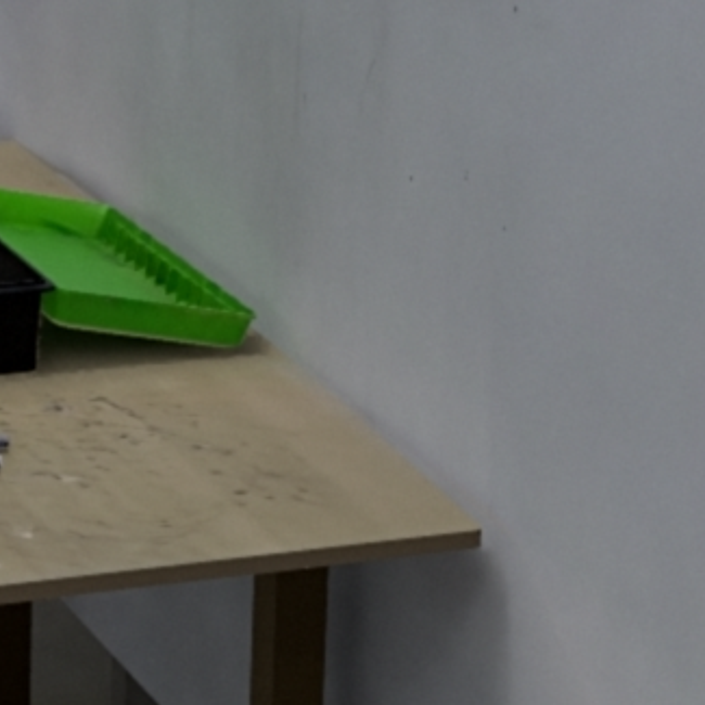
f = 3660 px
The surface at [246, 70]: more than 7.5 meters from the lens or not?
no

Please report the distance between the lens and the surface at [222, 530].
2.79 meters

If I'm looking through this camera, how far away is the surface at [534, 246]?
2.73 meters

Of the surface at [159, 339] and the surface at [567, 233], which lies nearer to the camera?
the surface at [567, 233]

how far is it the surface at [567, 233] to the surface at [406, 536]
0.28 meters

